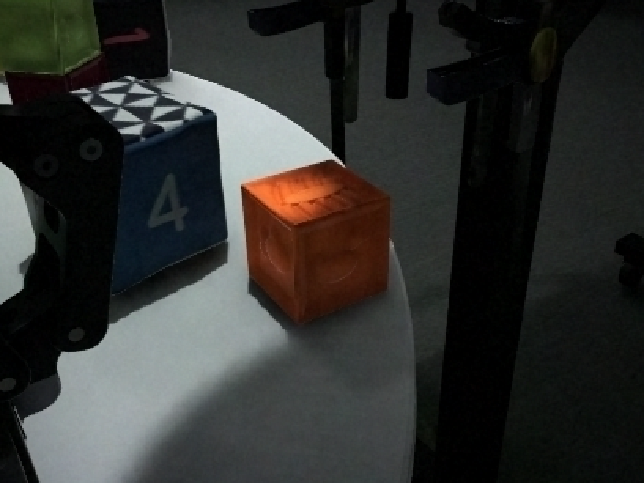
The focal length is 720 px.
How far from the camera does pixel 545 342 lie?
4.899 ft

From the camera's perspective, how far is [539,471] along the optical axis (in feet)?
3.92

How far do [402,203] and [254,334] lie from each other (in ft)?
5.74

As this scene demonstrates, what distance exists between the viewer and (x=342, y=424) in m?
0.29

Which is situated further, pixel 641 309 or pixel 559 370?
pixel 641 309

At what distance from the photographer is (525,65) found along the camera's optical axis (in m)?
0.51

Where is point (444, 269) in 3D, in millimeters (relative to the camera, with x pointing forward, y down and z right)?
(1748, 69, 301)

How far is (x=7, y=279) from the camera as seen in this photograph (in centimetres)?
38.3

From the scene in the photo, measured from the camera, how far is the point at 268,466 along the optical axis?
26.8 centimetres

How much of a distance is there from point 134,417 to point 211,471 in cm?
4.5

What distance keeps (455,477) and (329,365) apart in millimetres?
702

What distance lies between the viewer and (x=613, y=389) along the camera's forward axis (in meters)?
1.36

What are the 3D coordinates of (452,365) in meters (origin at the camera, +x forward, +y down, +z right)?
(0.873, 0.153, 0.160)

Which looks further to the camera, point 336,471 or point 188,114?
point 188,114

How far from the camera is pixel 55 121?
160mm

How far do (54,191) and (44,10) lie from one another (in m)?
0.39

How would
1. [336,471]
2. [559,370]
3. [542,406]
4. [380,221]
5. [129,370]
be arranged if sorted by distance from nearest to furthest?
1. [336,471]
2. [129,370]
3. [380,221]
4. [542,406]
5. [559,370]
